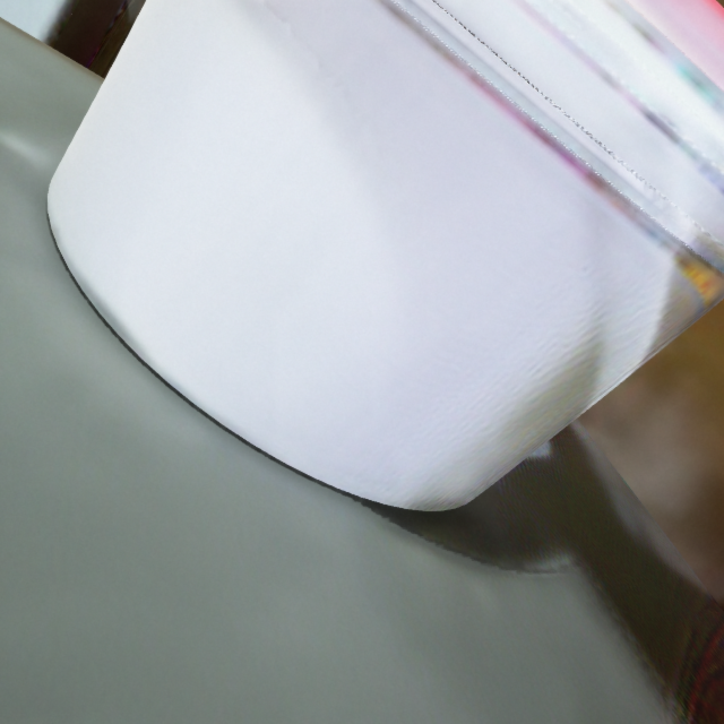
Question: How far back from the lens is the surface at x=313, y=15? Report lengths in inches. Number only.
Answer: 5.7

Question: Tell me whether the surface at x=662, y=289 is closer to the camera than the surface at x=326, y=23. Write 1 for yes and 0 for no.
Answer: 0

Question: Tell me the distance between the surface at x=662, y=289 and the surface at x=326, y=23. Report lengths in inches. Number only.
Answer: 3.3

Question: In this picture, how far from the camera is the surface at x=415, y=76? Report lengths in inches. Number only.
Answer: 5.5

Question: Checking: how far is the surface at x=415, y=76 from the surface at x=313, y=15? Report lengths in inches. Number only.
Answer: 0.9

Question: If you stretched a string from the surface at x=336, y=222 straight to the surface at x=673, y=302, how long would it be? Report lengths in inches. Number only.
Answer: 3.0

